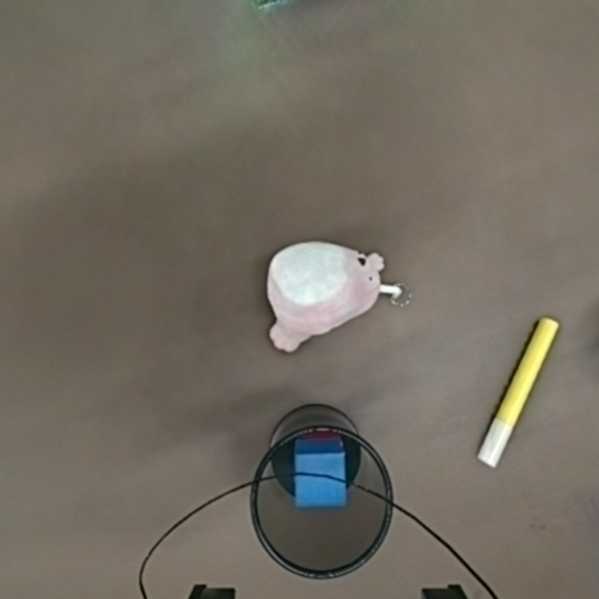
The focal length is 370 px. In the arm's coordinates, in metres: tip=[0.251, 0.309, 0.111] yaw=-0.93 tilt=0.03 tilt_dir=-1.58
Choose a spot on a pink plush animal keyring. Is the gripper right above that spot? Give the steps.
Pink plush animal keyring: at (325, 293)
Where the gripper would land: (317, 480)
Offset right in the picture ≈ 0.007 m
Offset up in the picture ≈ 0.130 m
Picture right, in the arm's axes = (cos(yaw), sin(yaw)) = (cos(-0.93), sin(-0.93)) = (0.598, -0.802)
Picture up, in the arm's axes = (-sin(yaw), cos(yaw)) = (0.802, 0.598)
Move = offset right · picture right + offset up · picture up = 0.007 · (0.598, -0.802) + 0.130 · (0.802, 0.598) = (0.108, 0.072) m
Goal = tip + move = (0.251, 0.309) + (0.108, 0.072) = (0.359, 0.381) m
Length of the move = √(0.108² + 0.072²) = 0.130 m
Lined up (within 0.02 m)? 0.130 ≥ 0.02, so no
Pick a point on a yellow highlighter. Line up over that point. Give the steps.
Yellow highlighter: at (547, 328)
Where the gripper would land: (317, 480)
Offset right in the picture ≈ 0.209 m
Offset up in the picture ≈ 0.104 m
Picture right, in the arm's axes = (cos(yaw), sin(yaw)) = (cos(-0.93), sin(-0.93)) = (0.598, -0.802)
Picture up, in the arm's axes = (-sin(yaw), cos(yaw)) = (0.802, 0.598)
Move = offset right · picture right + offset up · picture up = 0.209 · (0.598, -0.802) + 0.104 · (0.802, 0.598) = (0.208, -0.105) m
Goal = tip + move = (0.251, 0.309) + (0.208, -0.105) = (0.459, 0.204) m
Length of the move = √(0.208² + (-0.105)²) = 0.233 m
Lined up before the move (within 0.02 m)? 0.233 ≥ 0.02, so no
